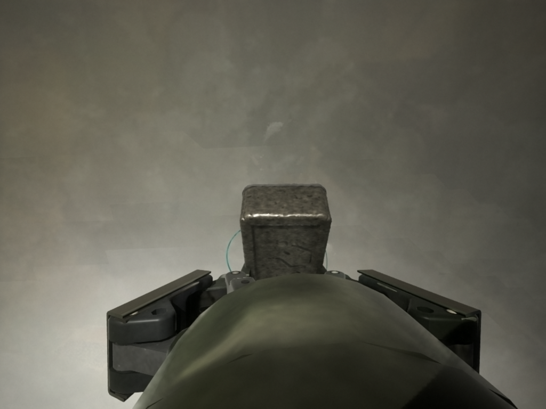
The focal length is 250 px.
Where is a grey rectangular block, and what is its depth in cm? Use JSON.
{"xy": [276, 236], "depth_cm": 14.7}
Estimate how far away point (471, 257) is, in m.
0.401
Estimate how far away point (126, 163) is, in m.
0.357
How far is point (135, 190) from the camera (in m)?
0.369
